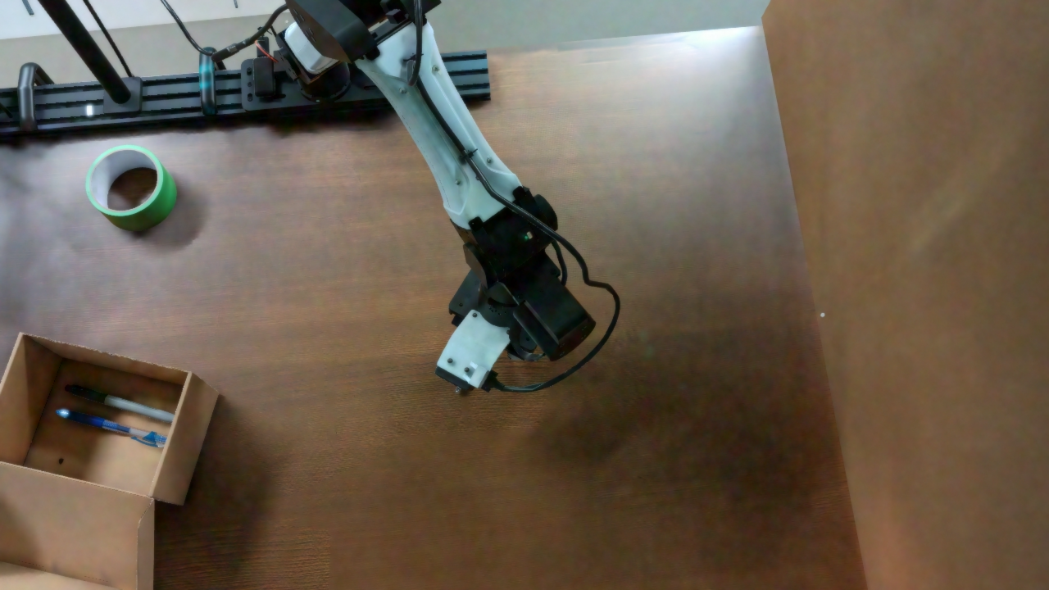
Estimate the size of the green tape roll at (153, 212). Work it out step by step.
True size ≈ 10.2 cm
Edges: (99, 155), (163, 219)
Apparent size = √((163 − 99)² + (219 − 155)²) = 91 px
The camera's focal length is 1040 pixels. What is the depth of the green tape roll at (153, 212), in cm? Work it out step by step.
Depth = focal length × true size ÷ apparent size = 1040 × 10.2 ÷ 91 = 116.6 cm
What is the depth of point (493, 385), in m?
1.066
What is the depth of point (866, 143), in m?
1.041
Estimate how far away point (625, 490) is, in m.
1.150
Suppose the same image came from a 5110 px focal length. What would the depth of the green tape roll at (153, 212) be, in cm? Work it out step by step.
Depth = focal length × true size ÷ apparent size = 5110 × 10.2 ÷ 91 = 572.8 cm
